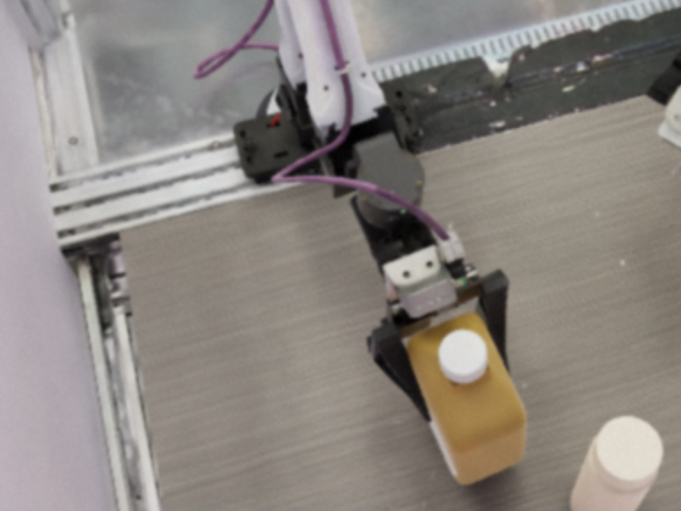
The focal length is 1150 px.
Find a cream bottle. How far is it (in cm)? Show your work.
Location: (595, 496)
Endpoints: (578, 477), (637, 508)
Size in pixels = sqrt((637 - 578)^2 + (508 - 477)^2) = 67 px
Physical size: about 5.6 cm
Distance = focal length * physical size / size in pixels = 1150 * 5.6 / 67 = 96.1 cm
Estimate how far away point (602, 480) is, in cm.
94.9
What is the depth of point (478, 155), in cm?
128.7
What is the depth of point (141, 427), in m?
1.172
